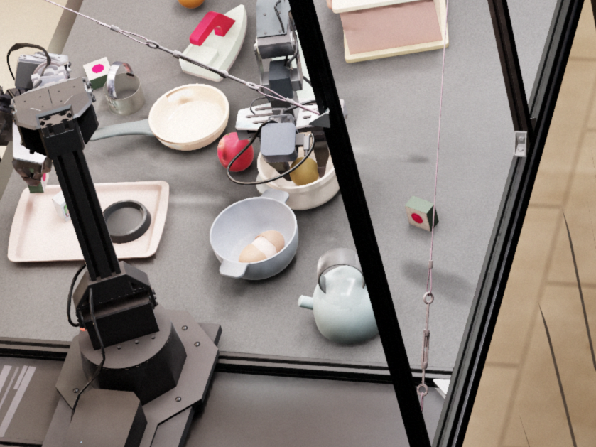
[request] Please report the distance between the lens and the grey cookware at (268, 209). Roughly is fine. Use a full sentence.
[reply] Looking through the camera, the grey cookware at (268, 209) is about 15 feet away.
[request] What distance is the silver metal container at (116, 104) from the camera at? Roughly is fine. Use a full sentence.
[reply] From where the picture was taken, the silver metal container at (116, 104) is about 15 feet away.
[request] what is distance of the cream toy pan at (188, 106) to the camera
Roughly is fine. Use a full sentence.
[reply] Relative to the camera, the cream toy pan at (188, 106) sits at a depth of 15 feet.
